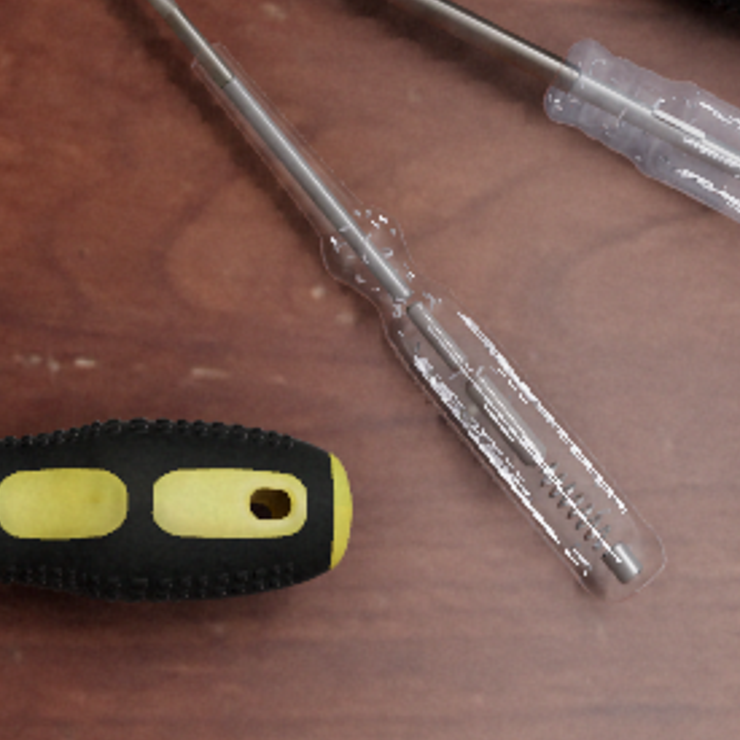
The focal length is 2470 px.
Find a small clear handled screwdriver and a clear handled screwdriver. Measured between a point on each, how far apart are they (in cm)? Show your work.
Small clear handled screwdriver: at (563, 509), depth ≈ 37.3 cm
Clear handled screwdriver: at (714, 135), depth ≈ 39.8 cm
Gap across the image ≈ 6.4 cm
Depth gap = 39.8 − 37.3 = 2.5 cm
Distance = √(gap across the image² + depth gap²) = √(6.4² + 2.5²) = 6.9 cm
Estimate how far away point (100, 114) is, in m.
0.39
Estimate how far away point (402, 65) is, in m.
0.41
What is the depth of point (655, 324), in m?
0.40
